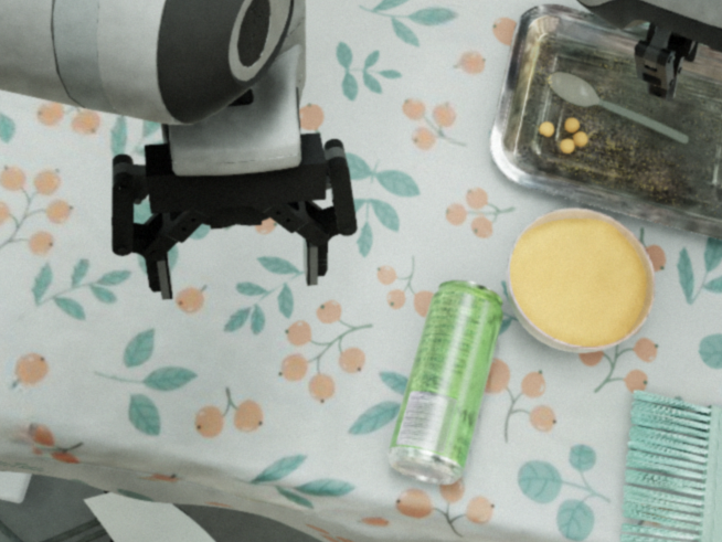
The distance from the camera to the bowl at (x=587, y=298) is 882 millimeters.
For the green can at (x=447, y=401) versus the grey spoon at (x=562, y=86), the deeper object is the grey spoon.
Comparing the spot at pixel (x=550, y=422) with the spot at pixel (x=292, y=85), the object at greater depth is the spot at pixel (x=550, y=422).
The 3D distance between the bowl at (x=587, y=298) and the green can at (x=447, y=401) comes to 149 millimeters.
